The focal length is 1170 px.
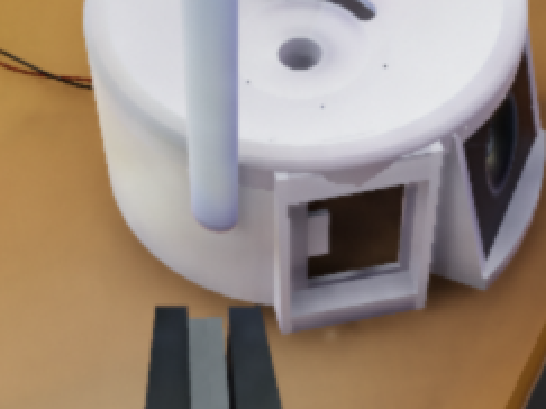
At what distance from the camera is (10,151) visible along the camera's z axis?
30.4 cm

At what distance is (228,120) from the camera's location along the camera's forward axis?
21.8 cm

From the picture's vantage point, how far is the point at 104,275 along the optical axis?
280 mm

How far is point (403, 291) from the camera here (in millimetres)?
270

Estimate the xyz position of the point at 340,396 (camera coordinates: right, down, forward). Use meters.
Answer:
(0.015, 0.043, 0.261)

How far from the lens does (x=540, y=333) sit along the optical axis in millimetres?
271

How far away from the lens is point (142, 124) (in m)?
0.242

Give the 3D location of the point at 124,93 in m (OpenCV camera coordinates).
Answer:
(-0.031, -0.023, 0.245)

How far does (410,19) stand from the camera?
0.899 ft

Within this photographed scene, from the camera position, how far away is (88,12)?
0.852ft

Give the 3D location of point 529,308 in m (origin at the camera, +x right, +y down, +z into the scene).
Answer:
(0.058, 0.024, 0.275)

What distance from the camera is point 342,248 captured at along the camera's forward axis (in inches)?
11.22
